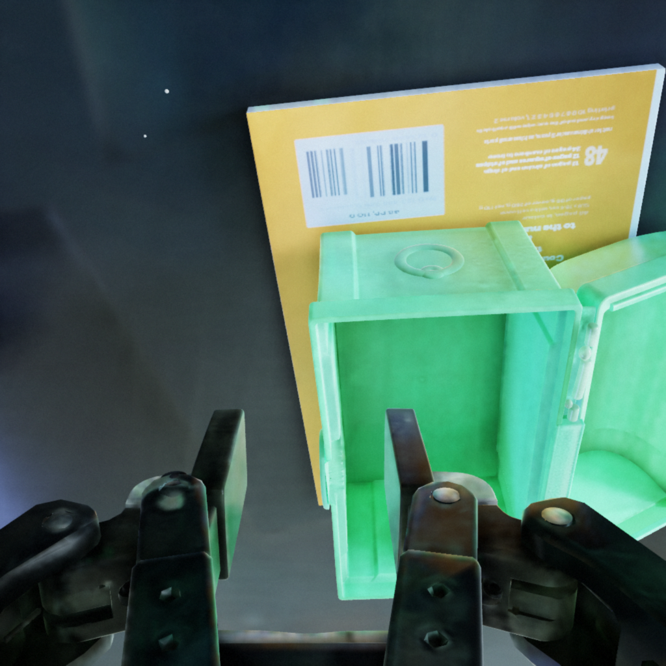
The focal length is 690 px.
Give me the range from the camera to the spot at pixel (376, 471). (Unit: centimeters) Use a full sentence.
The depth of the spot at pixel (376, 471) is 31.1 cm.
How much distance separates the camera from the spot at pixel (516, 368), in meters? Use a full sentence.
The estimated depth of the spot at pixel (516, 368) from the camera is 0.253 m.
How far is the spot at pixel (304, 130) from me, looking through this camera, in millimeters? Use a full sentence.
The spot at pixel (304, 130) appears at a camera distance of 223 mm.
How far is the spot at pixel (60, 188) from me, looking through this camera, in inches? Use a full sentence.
The spot at pixel (60, 188) has a depth from the camera of 9.5 in.
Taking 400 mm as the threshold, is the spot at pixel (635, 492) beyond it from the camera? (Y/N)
N.
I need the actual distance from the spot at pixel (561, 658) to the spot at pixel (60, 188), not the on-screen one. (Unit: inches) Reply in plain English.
Straight-line distance, the spot at pixel (561, 658) to the spot at pixel (60, 188): 8.4 in.
